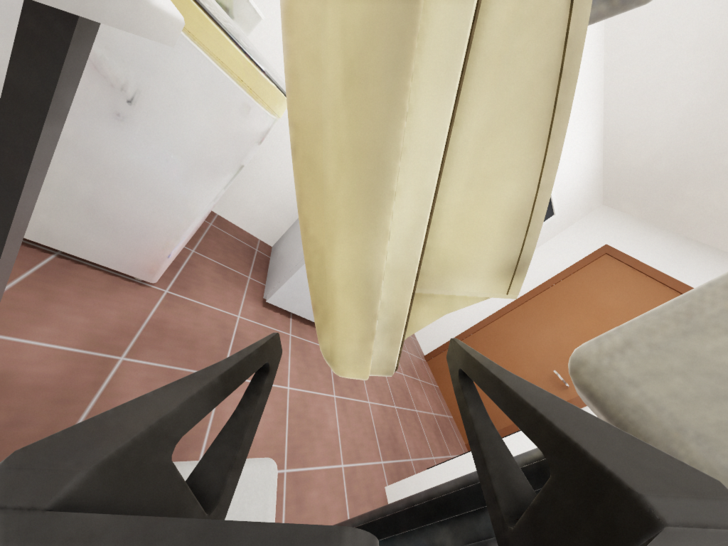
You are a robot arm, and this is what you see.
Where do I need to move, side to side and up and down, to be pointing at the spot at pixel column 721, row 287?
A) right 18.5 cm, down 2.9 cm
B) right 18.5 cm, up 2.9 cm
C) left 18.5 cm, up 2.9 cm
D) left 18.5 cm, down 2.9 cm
B)

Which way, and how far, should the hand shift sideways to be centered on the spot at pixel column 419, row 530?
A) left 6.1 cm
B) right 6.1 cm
B)

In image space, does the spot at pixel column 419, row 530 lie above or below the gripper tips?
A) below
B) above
A)

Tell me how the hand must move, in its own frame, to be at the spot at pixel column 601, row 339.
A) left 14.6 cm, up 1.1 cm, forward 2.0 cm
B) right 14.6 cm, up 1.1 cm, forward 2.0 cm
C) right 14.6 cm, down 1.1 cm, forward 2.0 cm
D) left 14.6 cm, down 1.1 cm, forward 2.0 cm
C)

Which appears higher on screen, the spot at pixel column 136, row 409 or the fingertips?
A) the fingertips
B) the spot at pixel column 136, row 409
A)

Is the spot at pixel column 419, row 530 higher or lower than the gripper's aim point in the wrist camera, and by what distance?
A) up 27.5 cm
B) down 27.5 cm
B)

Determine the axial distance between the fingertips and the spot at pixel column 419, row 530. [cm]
1.2 cm

